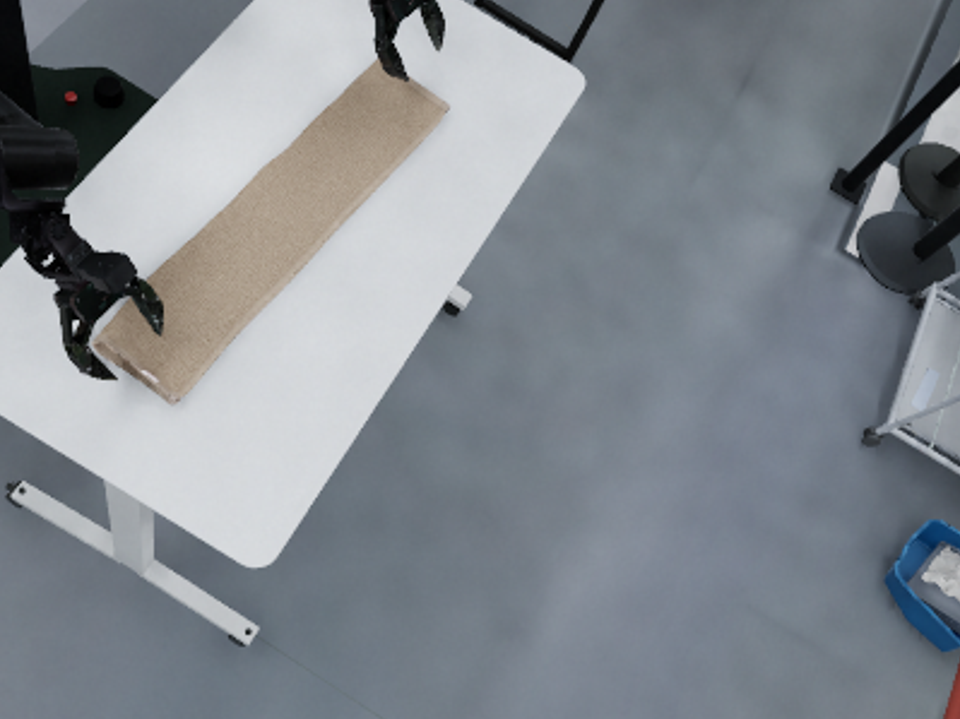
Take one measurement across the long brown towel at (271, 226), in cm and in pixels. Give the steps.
Real size ≈ 16.5 cm
Endpoints: (237, 194), (309, 262)
Apparent size = √((309 − 237)² + (262 − 194)²) = 99 px
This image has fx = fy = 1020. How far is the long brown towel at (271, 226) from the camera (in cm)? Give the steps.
Depth = focal length × real size / apparent size = 1020 × 16.5 / 99 = 170.0 cm
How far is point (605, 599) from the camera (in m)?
2.423
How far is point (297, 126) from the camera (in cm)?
178.1
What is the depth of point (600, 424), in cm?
260.8
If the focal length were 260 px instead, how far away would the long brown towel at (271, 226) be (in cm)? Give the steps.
Depth = focal length × real size / apparent size = 260 × 16.5 / 99 = 43.3 cm
